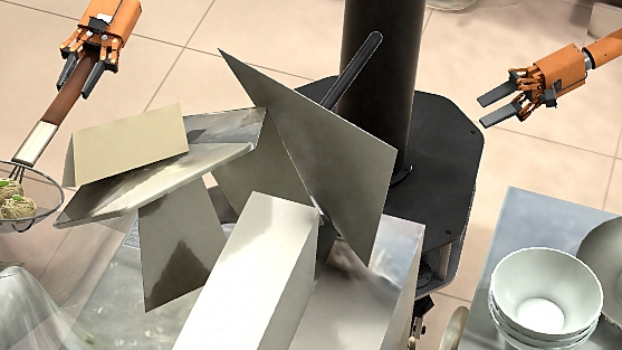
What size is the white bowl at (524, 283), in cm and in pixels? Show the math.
True size: about 16.8 cm
Edges: (495, 268), (596, 318)
Size in the image = sqrt((596 - 495)^2 + (318 - 268)^2) = 113 px
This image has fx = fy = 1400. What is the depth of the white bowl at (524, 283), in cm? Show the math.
Distance = focal length * true size / size in the image = 1400 * 16.8 / 113 = 208.1 cm
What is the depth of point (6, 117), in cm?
359.3
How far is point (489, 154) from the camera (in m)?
3.604
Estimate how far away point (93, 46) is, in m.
2.402
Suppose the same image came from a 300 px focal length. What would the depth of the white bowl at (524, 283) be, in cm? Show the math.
Distance = focal length * true size / size in the image = 300 * 16.8 / 113 = 44.6 cm
